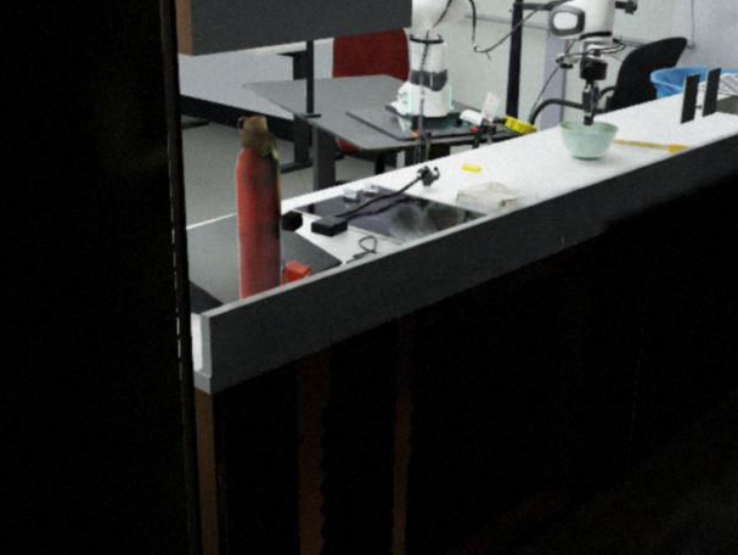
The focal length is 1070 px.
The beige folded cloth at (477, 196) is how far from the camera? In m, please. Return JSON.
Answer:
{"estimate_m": 2.56}
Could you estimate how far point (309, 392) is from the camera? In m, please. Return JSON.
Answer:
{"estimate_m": 1.88}
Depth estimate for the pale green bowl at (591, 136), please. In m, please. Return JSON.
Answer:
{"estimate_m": 2.93}
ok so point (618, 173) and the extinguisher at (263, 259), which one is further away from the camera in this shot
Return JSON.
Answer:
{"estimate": "point (618, 173)"}
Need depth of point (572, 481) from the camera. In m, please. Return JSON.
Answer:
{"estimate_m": 2.70}
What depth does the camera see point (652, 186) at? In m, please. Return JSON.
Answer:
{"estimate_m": 2.60}
